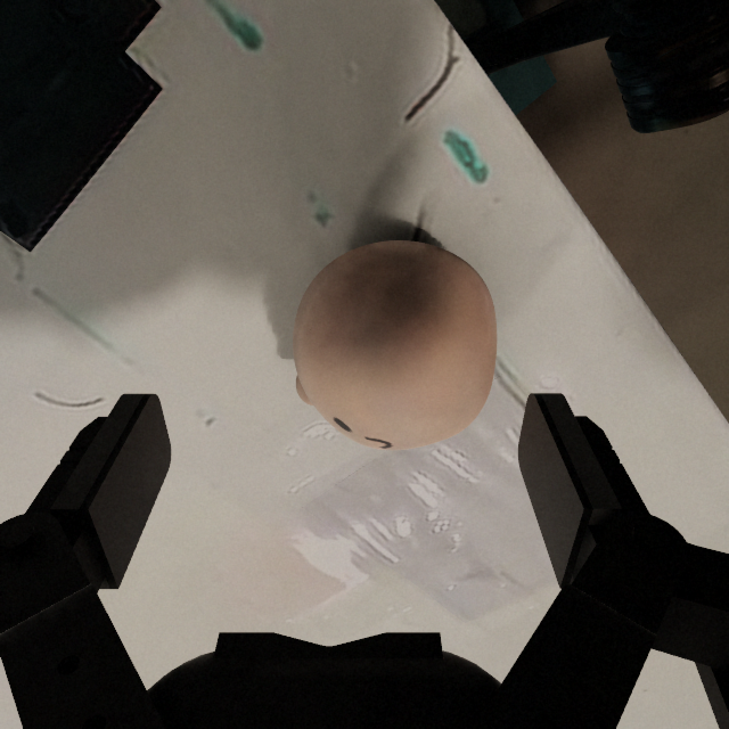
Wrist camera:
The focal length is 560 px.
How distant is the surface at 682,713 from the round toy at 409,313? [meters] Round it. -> 0.51 m.
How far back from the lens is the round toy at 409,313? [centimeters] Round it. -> 20 cm.
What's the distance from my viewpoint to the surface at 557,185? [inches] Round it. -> 10 in.
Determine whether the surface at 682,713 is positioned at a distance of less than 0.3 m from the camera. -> No.
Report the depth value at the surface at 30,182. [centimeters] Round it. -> 25 cm.
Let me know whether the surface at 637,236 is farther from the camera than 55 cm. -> Yes.
